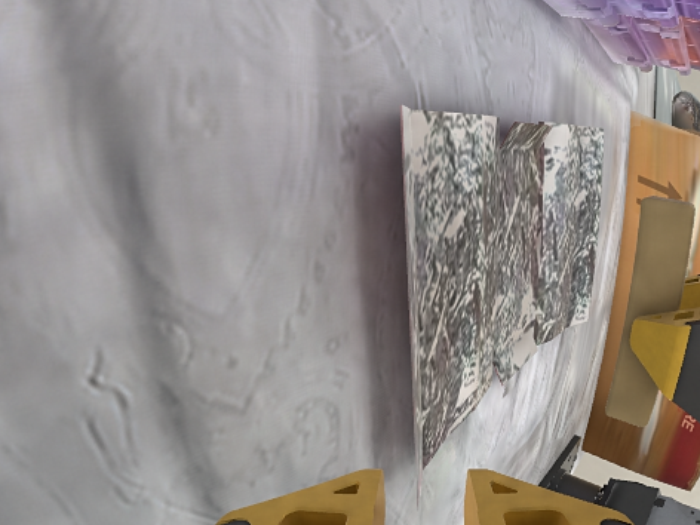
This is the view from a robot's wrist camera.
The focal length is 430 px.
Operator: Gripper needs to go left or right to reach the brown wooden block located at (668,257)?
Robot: Right
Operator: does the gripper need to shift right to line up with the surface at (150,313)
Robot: No
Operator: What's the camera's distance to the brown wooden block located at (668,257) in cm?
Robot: 16.7 centimeters
